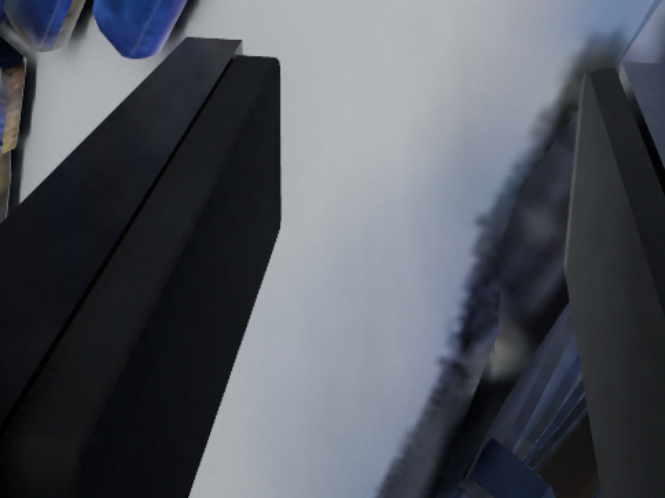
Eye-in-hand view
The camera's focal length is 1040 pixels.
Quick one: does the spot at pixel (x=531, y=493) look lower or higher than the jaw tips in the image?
Lower

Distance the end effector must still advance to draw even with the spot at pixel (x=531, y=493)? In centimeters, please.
Around 6.1 centimetres

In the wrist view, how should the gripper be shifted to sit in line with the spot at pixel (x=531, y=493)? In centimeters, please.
Right: 1.5 centimetres / down: 8.8 centimetres

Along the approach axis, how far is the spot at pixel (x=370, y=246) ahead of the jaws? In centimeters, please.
Around 4.7 centimetres

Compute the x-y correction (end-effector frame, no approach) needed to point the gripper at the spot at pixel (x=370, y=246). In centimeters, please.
Left: 0.9 centimetres / down: 3.5 centimetres

